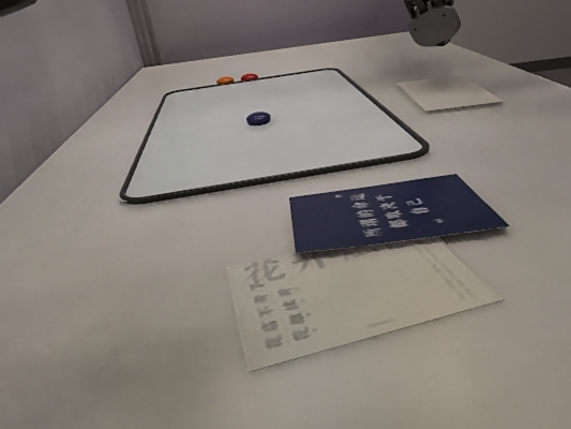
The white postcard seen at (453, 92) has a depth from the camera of 56.9 cm.
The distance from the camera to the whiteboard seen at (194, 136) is 53.9 cm.
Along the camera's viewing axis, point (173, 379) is 22.1 cm out.
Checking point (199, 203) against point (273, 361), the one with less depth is point (273, 361).
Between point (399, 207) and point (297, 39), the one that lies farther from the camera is point (297, 39).
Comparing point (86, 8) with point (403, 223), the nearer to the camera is point (403, 223).
